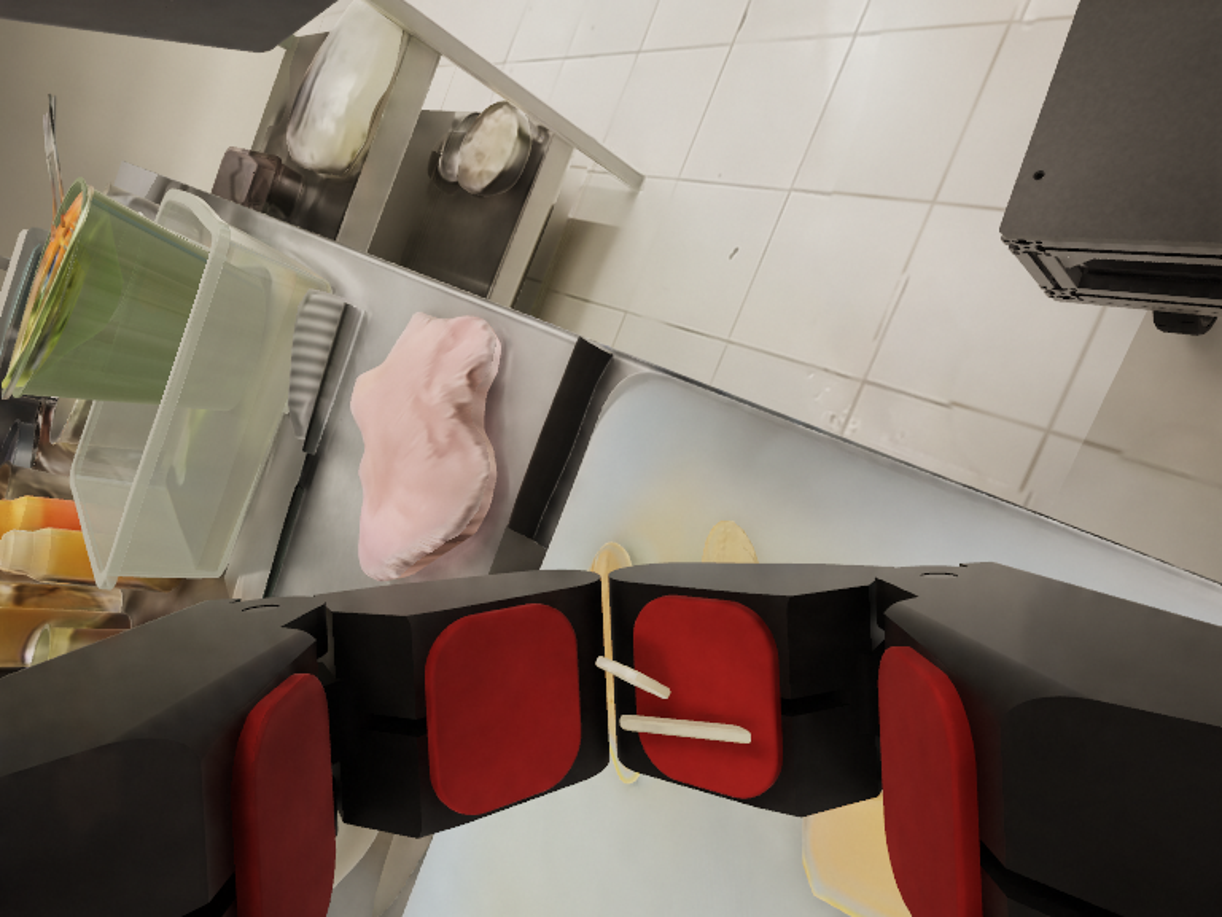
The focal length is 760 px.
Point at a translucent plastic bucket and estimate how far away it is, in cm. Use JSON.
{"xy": [147, 304], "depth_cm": 64.4}
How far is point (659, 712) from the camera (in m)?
0.143
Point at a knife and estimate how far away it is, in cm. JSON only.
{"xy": [336, 357], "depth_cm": 63.9}
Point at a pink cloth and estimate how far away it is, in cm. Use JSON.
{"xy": [455, 362], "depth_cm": 48.3}
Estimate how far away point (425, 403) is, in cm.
47.1
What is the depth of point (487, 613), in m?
0.134
